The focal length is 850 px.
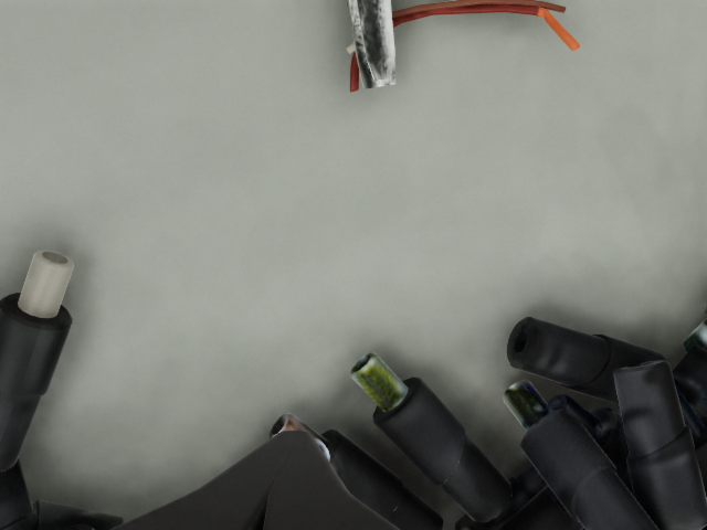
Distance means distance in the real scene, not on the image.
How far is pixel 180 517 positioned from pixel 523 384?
7.10 inches

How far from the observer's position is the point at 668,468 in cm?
21.7

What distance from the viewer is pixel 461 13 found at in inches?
7.76

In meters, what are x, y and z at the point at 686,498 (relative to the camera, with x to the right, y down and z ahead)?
(0.085, 0.060, 0.217)

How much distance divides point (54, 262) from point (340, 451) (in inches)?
3.48

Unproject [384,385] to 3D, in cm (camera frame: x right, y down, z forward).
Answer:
(0.8, 3.2, 22.6)

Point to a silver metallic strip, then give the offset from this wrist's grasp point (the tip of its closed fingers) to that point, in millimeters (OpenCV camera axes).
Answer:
(376, 63), offset (13, -73, 72)

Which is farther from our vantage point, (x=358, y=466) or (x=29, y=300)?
(x=358, y=466)

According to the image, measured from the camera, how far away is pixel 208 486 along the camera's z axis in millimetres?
80

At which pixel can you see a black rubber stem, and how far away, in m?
[601,358], 0.229 m

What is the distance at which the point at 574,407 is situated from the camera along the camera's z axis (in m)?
0.231

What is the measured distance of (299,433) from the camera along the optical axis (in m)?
0.109

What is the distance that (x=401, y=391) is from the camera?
0.228m

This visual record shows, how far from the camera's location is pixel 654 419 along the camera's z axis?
0.220 meters

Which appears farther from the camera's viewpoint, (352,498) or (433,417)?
(433,417)

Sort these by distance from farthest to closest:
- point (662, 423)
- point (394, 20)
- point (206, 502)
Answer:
1. point (662, 423)
2. point (394, 20)
3. point (206, 502)

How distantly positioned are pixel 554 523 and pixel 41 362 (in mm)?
139

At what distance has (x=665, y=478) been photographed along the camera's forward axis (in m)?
0.217
